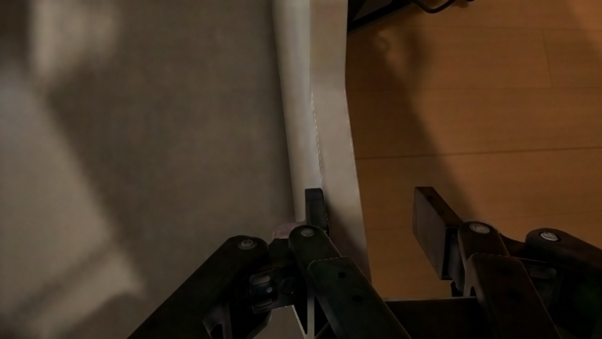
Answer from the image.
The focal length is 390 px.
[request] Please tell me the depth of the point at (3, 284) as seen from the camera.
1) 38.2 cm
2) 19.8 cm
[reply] 2) 19.8 cm
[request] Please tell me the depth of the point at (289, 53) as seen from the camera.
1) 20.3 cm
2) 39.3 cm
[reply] 1) 20.3 cm
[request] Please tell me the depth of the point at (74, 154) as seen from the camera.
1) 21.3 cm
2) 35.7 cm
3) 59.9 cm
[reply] 1) 21.3 cm
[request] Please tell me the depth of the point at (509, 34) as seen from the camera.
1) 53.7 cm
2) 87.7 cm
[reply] 2) 87.7 cm
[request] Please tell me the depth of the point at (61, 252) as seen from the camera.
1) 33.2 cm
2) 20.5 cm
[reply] 2) 20.5 cm
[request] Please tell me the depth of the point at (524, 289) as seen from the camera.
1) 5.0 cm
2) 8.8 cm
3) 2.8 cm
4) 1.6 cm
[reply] 2) 8.8 cm
